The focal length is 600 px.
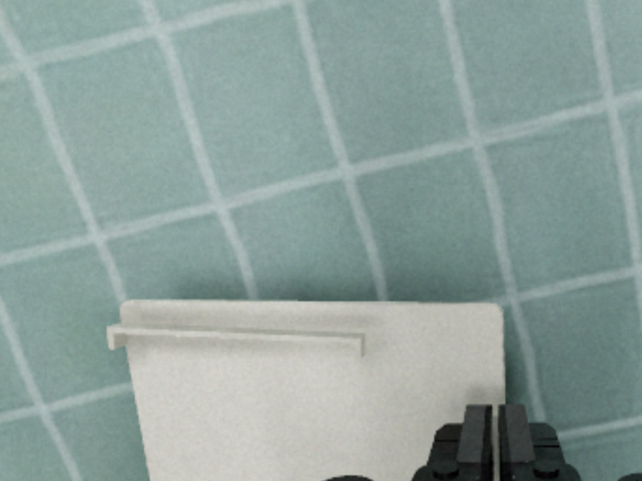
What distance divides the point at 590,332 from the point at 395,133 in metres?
0.08

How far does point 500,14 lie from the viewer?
0.558 feet

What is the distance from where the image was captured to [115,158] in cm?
20.2

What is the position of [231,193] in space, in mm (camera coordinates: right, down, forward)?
(-24, -12, 195)

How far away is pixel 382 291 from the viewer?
0.19 meters

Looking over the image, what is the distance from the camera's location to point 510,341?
0.581 ft

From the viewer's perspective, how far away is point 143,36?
195 mm

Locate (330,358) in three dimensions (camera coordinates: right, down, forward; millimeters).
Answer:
(3, 31, 160)

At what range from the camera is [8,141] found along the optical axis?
209 millimetres

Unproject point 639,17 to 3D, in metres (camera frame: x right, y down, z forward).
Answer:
(0.086, -0.061, 0.160)

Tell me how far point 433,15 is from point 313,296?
0.285 feet

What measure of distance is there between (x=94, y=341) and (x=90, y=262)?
2.5 cm

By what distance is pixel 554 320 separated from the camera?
0.566ft

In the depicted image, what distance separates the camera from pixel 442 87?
17.6cm

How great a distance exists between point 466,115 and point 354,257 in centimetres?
5.3

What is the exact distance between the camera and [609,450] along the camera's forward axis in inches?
6.67
